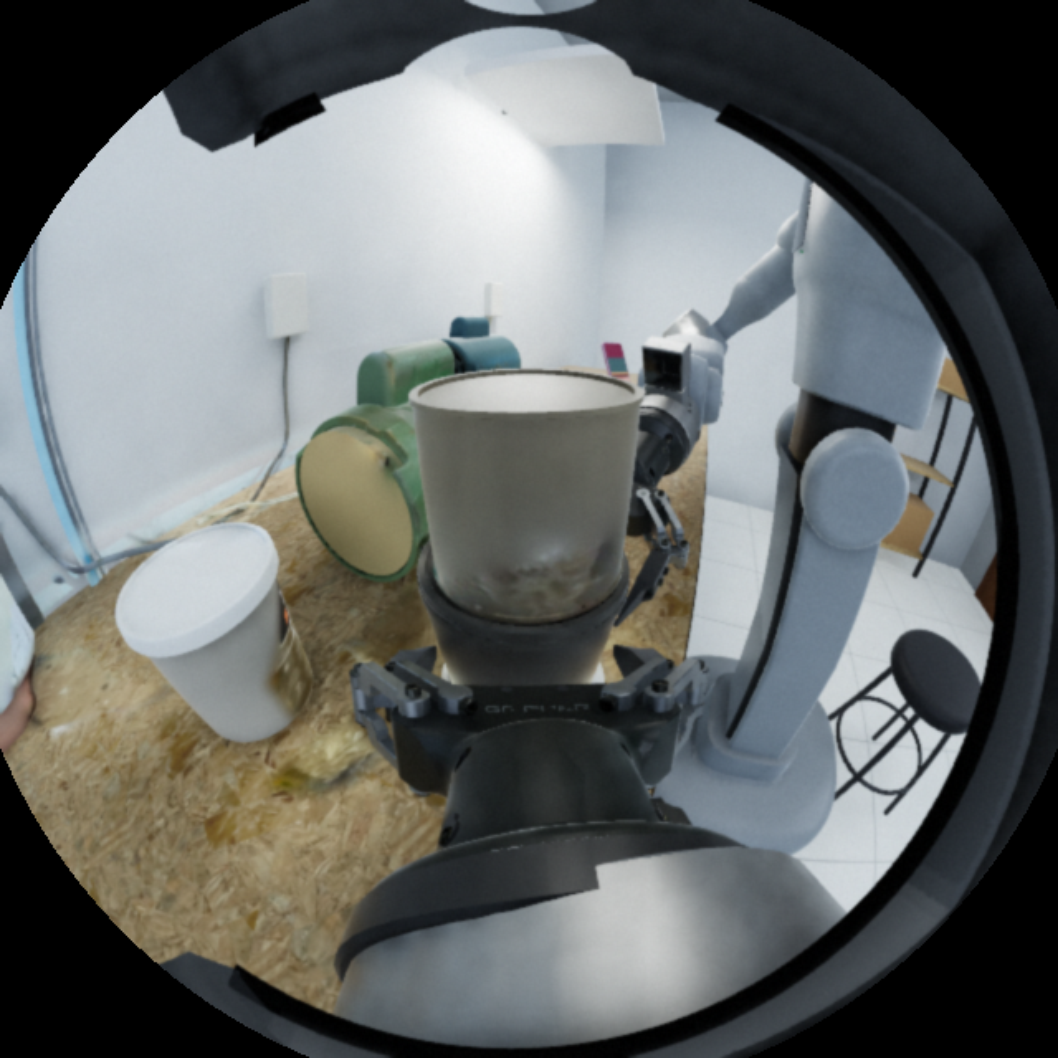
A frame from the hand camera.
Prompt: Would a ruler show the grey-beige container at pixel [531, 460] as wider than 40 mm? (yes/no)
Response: Yes

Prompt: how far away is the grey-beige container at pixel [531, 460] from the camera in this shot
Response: 0.136 m

